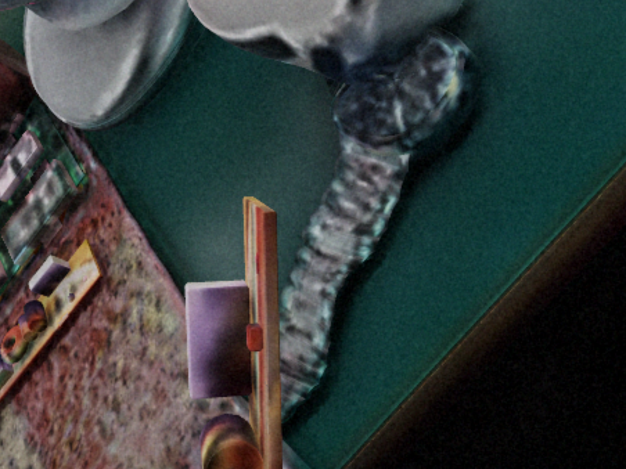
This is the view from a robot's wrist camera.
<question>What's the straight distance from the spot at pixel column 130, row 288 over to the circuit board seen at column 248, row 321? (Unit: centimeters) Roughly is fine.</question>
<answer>20 cm or so.</answer>
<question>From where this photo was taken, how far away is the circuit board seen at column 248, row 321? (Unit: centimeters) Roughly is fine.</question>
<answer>Roughly 12 cm from the viewpoint.</answer>
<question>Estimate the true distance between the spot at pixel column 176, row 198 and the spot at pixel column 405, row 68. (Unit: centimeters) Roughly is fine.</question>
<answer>About 11 cm.</answer>
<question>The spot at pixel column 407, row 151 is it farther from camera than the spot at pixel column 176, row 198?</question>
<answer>no</answer>
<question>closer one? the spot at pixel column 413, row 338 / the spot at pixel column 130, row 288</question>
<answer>the spot at pixel column 413, row 338</answer>
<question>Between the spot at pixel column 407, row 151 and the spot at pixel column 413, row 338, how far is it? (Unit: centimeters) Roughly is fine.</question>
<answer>6 cm or so.</answer>
